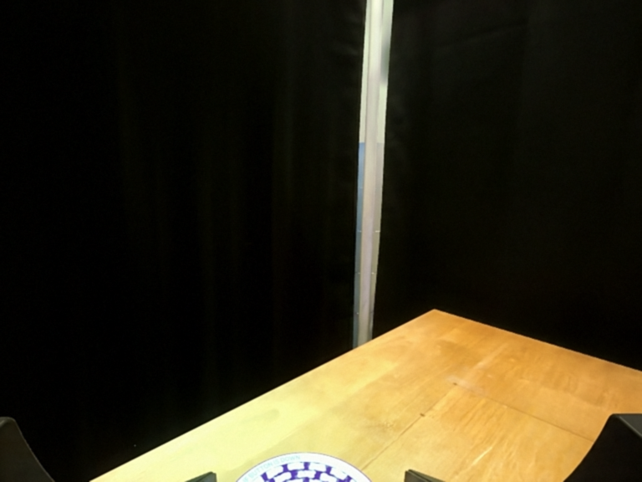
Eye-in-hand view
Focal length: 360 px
Tell me how much more distant the spot at pixel (303, 351) is than the spot at pixel (522, 283). Tell me briefly.
Answer:
0.183 m farther.
how far away is the spot at pixel (288, 252) from the camera in this shot
Answer in a sentence.
Answer:
That's 0.792 m.
In terms of distance to the camera, which is greater: the spot at pixel (531, 139) or the spot at pixel (445, 264)? Answer in a sentence.
Answer:
The spot at pixel (445, 264) lies farther out.
Give me the range from the camera to the spot at pixel (570, 259). Answer in a sentence.
Answer:
Its depth is about 0.624 m.
Tell me the distance from the camera to the spot at pixel (470, 459). Tell me briefly.
Answer:
Looks like 0.339 m.
